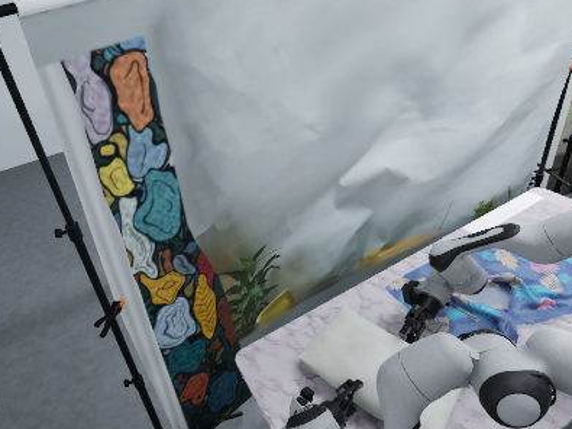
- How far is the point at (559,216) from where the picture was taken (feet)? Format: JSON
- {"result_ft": 3.9}
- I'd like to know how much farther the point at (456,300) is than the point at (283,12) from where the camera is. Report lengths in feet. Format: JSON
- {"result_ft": 1.1}
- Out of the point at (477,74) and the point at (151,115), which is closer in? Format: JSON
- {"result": "point at (151,115)"}
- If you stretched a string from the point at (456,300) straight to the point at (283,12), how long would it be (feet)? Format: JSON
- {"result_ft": 3.5}
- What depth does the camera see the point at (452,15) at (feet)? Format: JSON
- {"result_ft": 5.0}
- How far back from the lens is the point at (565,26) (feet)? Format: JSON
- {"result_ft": 5.6}
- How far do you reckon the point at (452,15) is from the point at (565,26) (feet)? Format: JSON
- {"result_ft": 1.6}
